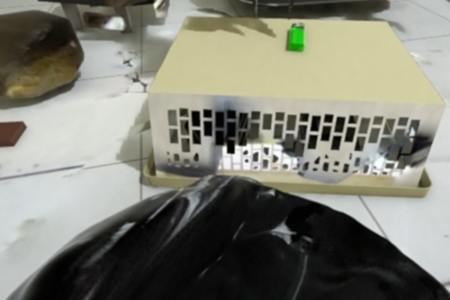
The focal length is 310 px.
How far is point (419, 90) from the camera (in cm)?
38.0
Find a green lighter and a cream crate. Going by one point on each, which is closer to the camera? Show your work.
Green lighter: at (297, 45), depth ≈ 44.9 cm
Cream crate: at (253, 80), depth ≈ 39.4 cm
Compare the depths: 39.4 < 44.9
Closer to the camera: cream crate
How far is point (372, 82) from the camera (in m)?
0.39
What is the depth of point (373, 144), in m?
0.40
